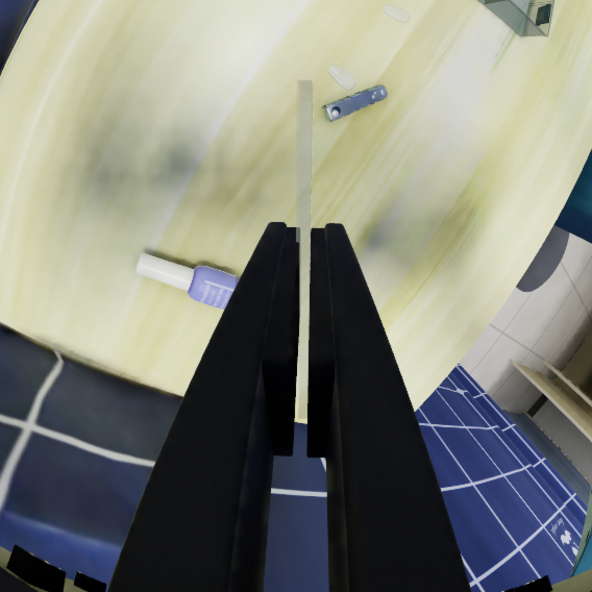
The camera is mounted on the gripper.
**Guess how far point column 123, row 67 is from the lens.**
That's 0.163 metres.

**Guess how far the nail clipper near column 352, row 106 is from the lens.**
That's 0.209 metres.

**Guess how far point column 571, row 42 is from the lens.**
That's 0.211 metres.

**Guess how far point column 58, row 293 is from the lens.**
That's 0.233 metres.

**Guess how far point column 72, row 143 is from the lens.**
That's 0.179 metres.

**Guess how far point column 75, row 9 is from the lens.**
That's 0.127 metres.

